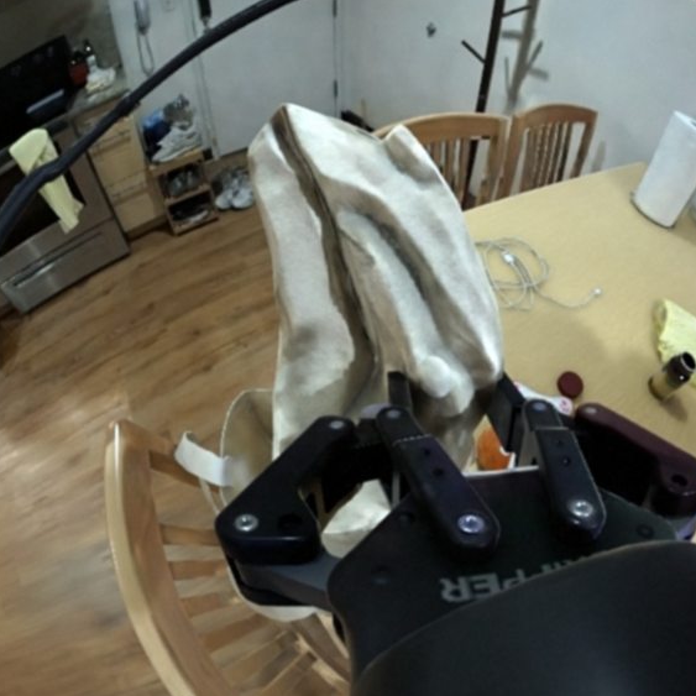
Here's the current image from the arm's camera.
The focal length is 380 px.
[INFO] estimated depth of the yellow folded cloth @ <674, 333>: 500 millimeters
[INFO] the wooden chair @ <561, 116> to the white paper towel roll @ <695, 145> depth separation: 410 millimeters
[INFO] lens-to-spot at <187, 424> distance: 1279 millimeters
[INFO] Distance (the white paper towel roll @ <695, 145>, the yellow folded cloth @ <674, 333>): 480 millimeters
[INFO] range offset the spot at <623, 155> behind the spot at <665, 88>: 287 millimeters
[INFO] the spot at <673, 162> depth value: 588 millimeters
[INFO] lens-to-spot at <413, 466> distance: 88 millimeters
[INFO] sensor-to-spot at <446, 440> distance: 142 millimeters
